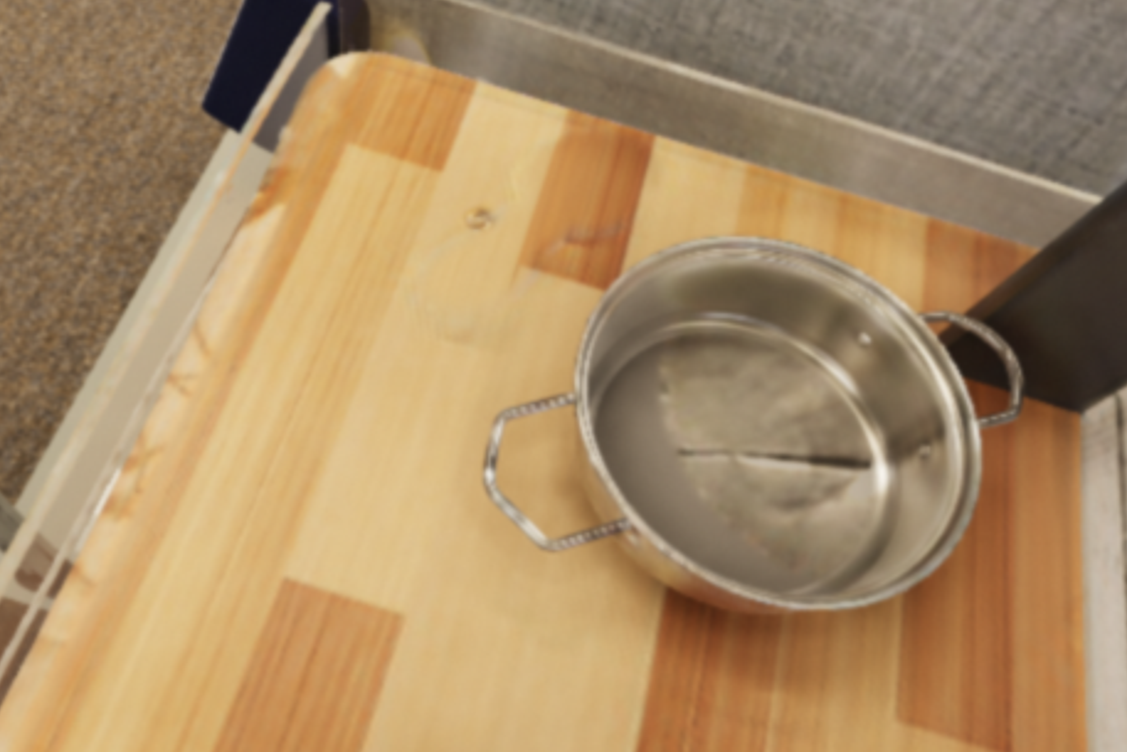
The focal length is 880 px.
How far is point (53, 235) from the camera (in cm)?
86.2
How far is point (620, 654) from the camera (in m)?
0.209
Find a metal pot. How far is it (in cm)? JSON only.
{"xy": [827, 422], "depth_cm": 24.2}
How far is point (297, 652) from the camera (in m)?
0.201
